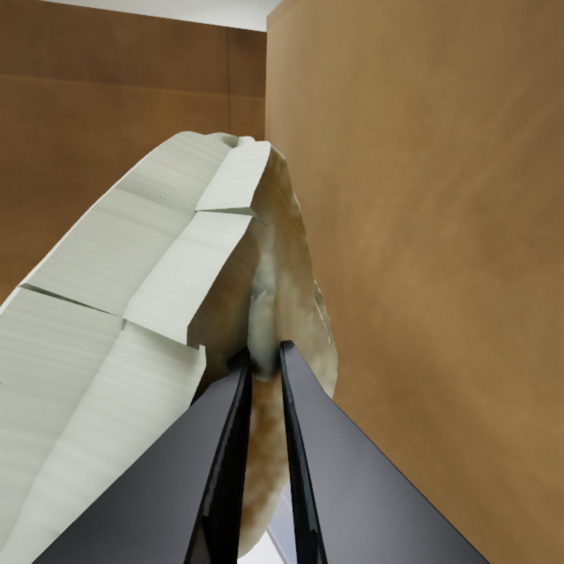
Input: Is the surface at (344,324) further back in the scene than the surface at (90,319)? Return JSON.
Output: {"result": true}
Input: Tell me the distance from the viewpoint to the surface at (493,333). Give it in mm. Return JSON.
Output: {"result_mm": 240}
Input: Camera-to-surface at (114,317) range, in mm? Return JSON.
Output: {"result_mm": 80}
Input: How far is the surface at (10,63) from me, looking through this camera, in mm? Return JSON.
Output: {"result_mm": 598}
